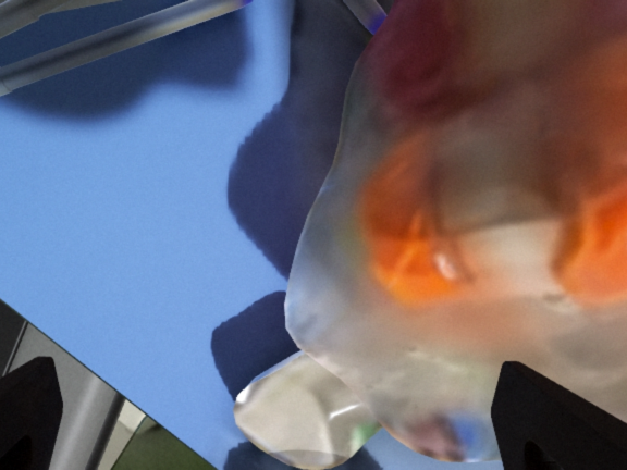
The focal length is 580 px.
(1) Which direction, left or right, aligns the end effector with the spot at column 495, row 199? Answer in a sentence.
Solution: To reach the spot at column 495, row 199, the hand has to go right.
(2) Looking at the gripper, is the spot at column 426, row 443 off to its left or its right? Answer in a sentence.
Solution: The side of the gripper that the spot at column 426, row 443 is on is the right.
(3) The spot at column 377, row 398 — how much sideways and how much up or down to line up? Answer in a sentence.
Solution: Centering the claw on the spot at column 377, row 398 means moving it 3.6cm to the right and 6.5cm down.
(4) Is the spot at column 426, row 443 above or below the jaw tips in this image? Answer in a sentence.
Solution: The spot at column 426, row 443 appears below the jaw tips in the image.
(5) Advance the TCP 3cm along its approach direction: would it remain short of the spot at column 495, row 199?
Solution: Yes
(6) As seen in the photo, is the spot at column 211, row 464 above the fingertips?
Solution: No.
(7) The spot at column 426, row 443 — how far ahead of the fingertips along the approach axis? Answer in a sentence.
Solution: Moving straight along its axis, the tool tip reaches the level of the spot at column 426, row 443 after 5.7cm.
